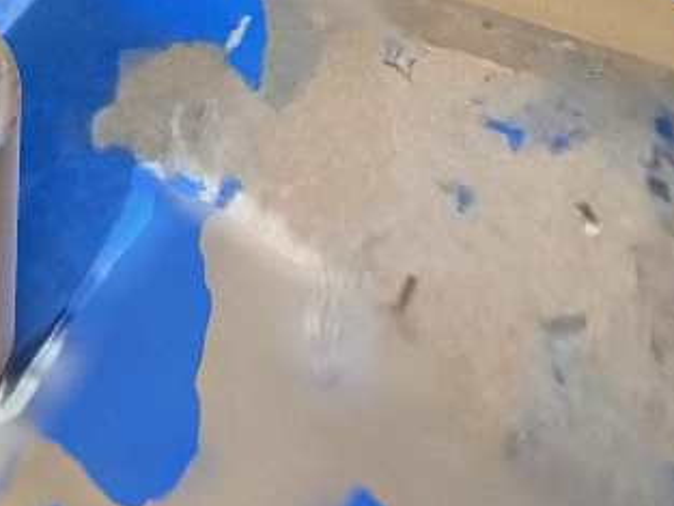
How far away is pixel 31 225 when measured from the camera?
42.7 cm

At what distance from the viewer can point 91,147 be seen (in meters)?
0.460

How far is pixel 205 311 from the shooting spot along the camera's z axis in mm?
429

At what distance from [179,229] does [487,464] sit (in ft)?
0.556

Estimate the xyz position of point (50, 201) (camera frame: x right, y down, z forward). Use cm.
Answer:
(-13.0, -2.4, 43.7)

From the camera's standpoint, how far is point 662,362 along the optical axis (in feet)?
1.590

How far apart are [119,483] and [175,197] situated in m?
0.142

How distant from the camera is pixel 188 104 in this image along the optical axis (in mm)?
492

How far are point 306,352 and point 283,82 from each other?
6.29 inches

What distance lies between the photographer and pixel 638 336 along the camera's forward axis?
0.490 m

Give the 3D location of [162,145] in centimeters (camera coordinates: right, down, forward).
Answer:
(-8.5, -5.3, 47.3)

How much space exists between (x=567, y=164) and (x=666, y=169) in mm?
60

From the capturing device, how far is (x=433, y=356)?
450mm

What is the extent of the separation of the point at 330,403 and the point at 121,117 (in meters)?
0.175

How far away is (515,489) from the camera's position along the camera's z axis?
0.424 metres

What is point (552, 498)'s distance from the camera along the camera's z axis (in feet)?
1.402

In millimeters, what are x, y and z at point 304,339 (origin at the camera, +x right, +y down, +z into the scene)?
(-15, 38, 435)

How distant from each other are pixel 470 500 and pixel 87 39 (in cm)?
29.2
